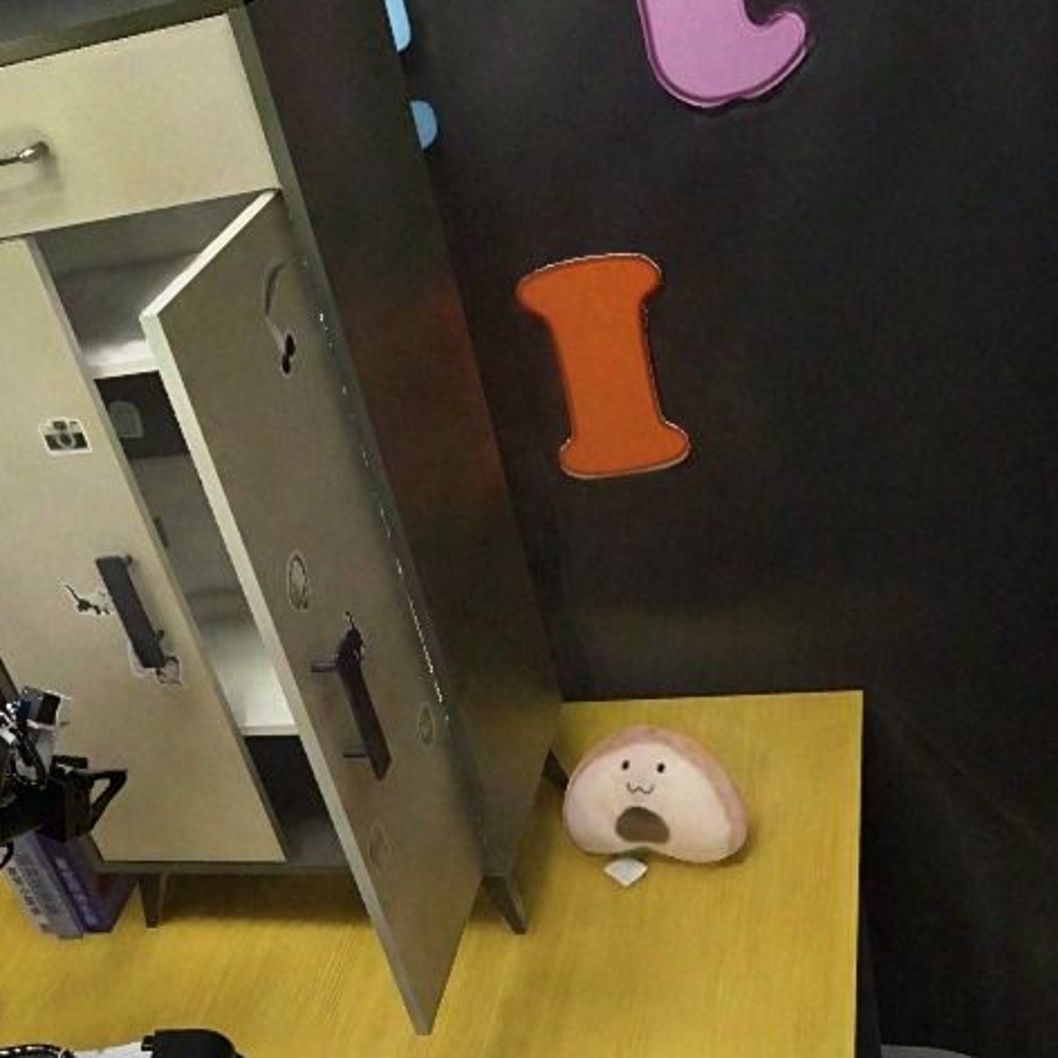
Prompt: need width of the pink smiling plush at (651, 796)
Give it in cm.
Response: Close to 22 centimetres.

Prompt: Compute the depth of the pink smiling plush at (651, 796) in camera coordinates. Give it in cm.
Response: Its depth is about 165 centimetres.

